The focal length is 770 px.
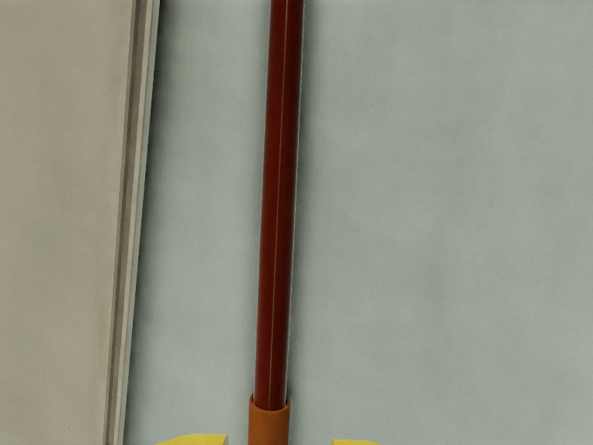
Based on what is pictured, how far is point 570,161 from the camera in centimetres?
14.8

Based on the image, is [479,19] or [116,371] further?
[116,371]

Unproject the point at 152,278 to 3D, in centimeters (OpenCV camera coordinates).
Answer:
(-3.0, 1.2, 16.2)

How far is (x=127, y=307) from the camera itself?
156 mm

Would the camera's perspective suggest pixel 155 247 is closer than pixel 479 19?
No

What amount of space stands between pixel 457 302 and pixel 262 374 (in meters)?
0.044

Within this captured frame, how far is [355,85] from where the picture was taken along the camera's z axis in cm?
14.1

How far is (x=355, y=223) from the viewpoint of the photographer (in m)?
0.155

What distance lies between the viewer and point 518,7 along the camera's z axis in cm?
13.4

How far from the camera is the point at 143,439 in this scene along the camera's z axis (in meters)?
0.184

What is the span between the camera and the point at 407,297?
16.3cm

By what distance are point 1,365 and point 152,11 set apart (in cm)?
8.9

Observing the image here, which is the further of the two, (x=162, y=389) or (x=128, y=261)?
(x=162, y=389)

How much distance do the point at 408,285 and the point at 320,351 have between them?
25 mm

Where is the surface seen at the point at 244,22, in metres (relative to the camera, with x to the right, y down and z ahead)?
(-0.009, -0.035, 0.136)

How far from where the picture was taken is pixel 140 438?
18.4cm

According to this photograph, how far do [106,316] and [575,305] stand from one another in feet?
0.325
